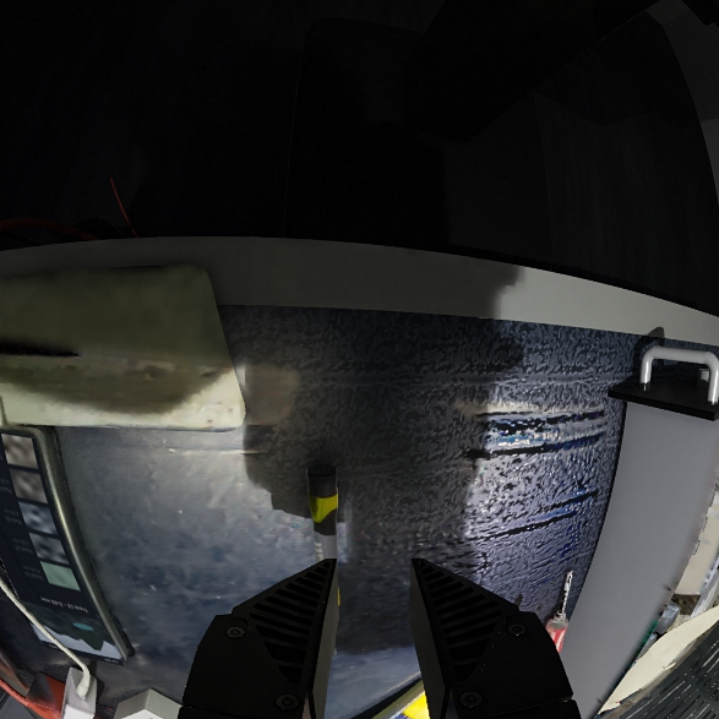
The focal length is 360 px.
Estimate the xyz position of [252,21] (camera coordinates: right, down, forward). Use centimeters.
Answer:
(-34.9, -108.3, 77.5)

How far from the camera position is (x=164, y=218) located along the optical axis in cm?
80.2

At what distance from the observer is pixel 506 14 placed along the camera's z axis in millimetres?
275

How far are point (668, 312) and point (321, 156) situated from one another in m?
0.583

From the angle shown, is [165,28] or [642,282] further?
[642,282]

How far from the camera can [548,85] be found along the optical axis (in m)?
1.024

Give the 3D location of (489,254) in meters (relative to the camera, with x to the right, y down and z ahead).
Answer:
(0.257, -0.210, 0.673)

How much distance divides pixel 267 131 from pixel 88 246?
0.904 m

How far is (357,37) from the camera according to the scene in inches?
22.36

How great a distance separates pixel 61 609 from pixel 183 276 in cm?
22.1

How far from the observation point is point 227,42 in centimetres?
76.9

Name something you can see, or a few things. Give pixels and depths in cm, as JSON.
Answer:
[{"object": "beige cloth", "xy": [44, 374], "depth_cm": 13.1}]

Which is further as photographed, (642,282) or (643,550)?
(642,282)

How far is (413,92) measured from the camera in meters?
0.556

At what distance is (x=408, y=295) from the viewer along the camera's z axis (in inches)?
7.07

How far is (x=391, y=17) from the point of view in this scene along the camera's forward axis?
2.850 feet

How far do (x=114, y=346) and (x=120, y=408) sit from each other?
0.030m

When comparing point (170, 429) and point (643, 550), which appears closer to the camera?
point (170, 429)
